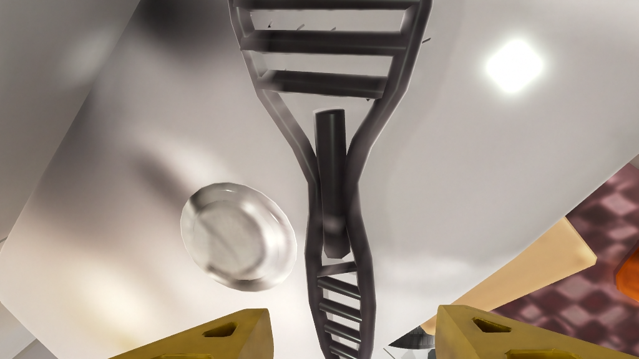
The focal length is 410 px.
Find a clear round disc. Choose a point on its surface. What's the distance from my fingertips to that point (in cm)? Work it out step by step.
Where the fingertips would meet: pixel (353, 325), depth ≈ 9.1 cm
Clear round disc: pixel (241, 234), depth ≈ 16.9 cm
Forward = object depth − fingertip depth = 16.9 − 9.1 = 7.8 cm
Right of the fingertips ≈ -3.9 cm
Down from the fingertips ≈ -1.0 cm
Distance = √(forward² + right² + down²) = √(7.8² + (-3.9)² + (-1.0)²) = 8.8 cm
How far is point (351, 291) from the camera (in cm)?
15.3
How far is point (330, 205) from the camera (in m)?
0.14
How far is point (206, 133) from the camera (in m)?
0.16
